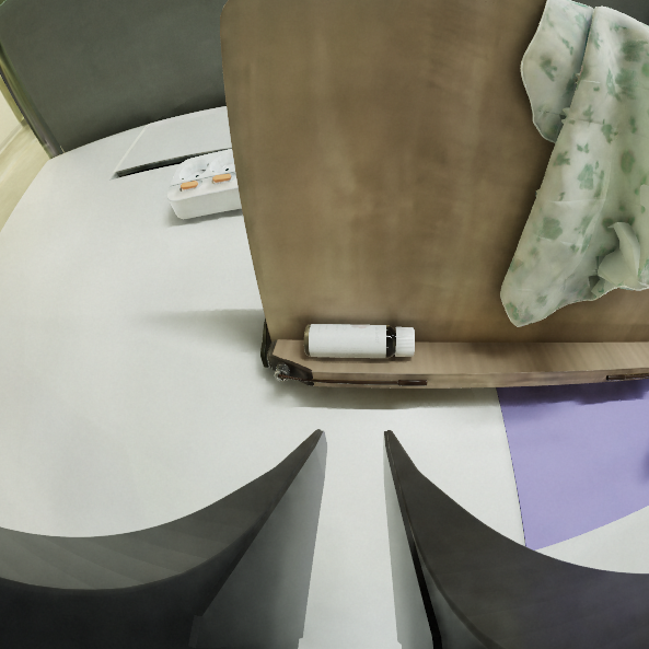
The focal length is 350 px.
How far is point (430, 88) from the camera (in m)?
0.15
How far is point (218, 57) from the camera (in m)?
0.42
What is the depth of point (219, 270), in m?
0.33
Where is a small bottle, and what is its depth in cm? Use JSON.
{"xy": [394, 342], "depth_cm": 24.1}
